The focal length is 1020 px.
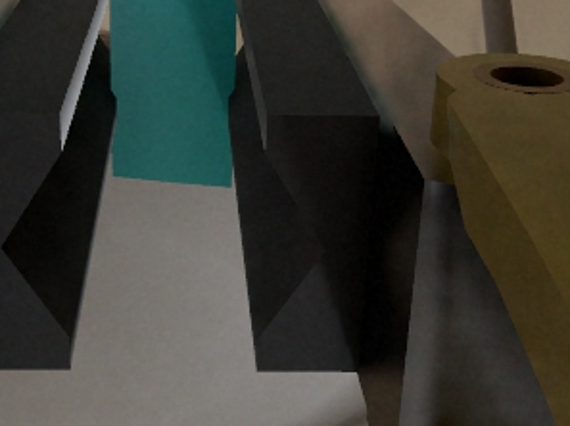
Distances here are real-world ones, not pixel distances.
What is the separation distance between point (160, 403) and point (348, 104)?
291 millimetres

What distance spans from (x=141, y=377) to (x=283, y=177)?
268 millimetres

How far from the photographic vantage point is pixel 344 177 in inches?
2.74

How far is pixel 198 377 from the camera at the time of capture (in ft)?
1.083

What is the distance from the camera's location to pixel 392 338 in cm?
6.4

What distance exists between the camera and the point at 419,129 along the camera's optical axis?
0.206ft

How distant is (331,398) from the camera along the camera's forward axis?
34.8 centimetres

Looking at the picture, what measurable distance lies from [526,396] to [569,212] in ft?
0.074

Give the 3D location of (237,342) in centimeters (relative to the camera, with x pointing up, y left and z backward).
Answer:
(-3.9, 1.5, -31.0)

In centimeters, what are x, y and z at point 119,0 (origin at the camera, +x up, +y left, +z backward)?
(2.5, 2.0, -11.9)

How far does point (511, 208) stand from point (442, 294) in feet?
0.056

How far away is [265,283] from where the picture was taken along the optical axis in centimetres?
7.9

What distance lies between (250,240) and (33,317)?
0.073 ft

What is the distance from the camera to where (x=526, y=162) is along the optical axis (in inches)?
1.79

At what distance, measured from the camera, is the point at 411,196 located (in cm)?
5.9

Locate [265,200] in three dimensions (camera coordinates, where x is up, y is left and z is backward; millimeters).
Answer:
(1, 2, -90)

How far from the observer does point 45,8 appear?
0.092 metres
